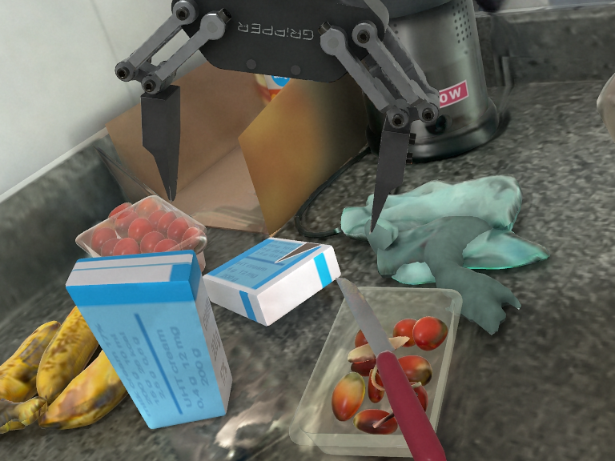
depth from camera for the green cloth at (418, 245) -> roughly 58.2cm
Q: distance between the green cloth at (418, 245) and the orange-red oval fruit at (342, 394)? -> roughly 16.5cm
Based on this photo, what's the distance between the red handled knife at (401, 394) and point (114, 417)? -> roughly 23.7cm
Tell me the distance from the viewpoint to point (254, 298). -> roughly 53.1cm
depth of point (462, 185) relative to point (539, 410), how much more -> roughly 18.7cm
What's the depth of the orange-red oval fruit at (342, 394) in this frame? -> roughly 46.5cm
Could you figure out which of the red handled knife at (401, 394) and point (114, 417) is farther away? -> point (114, 417)
